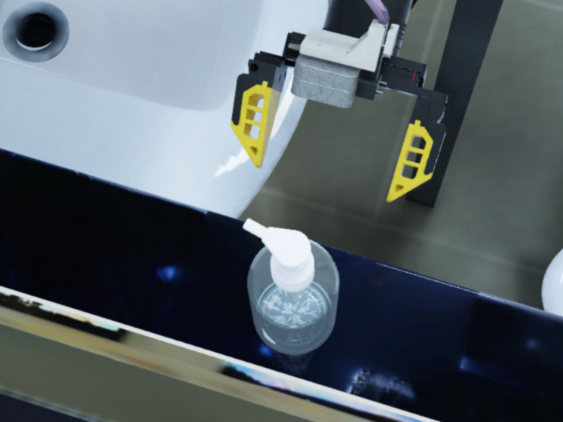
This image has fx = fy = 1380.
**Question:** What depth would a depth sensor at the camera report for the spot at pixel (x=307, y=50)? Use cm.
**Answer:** 89.7 centimeters

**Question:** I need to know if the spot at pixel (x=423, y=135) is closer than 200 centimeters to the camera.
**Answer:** Yes

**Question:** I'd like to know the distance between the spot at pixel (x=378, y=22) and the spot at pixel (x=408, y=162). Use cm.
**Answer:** 11.6 centimeters

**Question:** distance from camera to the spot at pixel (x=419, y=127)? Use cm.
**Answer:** 95.2 centimeters

